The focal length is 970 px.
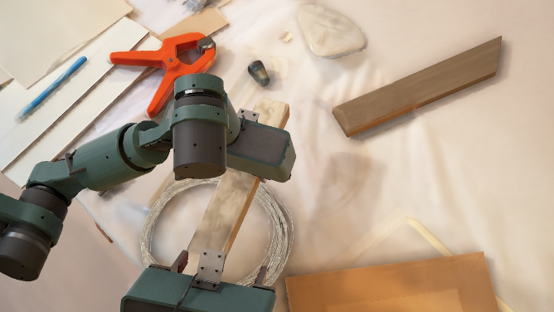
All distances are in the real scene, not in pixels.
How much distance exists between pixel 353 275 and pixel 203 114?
16.31 inches

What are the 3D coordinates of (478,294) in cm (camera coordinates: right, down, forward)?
(26.4, 18.0, 126.2)

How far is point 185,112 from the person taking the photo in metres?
0.96

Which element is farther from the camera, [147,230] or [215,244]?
[147,230]

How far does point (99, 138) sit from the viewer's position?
3.550 feet

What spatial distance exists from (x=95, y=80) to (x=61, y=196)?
1.040 ft

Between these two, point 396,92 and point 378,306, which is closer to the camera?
point 378,306

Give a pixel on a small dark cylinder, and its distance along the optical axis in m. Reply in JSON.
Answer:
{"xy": [256, 67], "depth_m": 1.438}

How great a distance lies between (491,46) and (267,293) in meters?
0.62

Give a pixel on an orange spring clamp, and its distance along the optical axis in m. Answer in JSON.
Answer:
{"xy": [139, 59], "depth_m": 1.441}

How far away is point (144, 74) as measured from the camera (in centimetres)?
145.9

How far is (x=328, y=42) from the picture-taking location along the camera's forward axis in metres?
1.48

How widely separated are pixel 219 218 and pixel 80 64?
39.3 cm

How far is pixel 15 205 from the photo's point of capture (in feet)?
3.70

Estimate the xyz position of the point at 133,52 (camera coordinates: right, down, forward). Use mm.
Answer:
(-214, -154, 1444)

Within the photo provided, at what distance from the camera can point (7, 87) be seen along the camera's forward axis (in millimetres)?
1439

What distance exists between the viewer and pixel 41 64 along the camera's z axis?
57.47 inches

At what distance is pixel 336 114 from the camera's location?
4.611 ft
